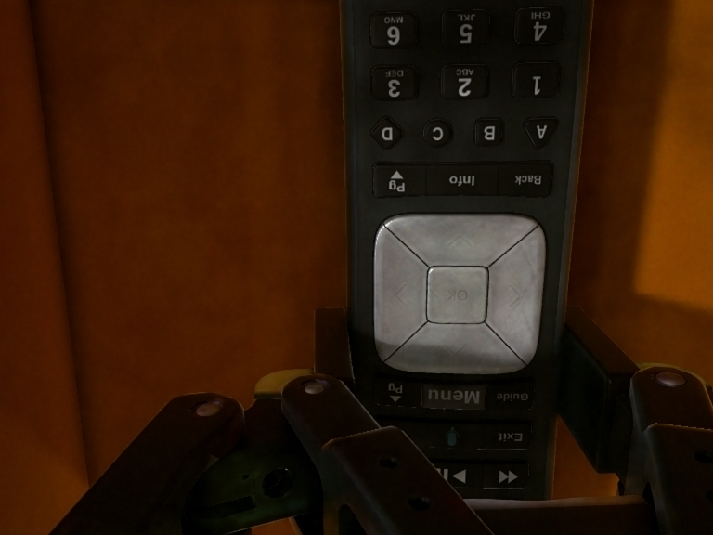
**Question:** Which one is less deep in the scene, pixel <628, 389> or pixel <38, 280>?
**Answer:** pixel <628, 389>

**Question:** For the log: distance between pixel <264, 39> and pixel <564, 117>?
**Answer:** 7.4 cm

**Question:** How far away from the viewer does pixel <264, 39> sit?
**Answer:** 17.0 cm

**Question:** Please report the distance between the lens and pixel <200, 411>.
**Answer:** 11.7 cm

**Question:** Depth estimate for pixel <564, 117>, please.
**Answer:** 13.9 cm

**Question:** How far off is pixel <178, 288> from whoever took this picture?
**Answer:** 18.8 cm

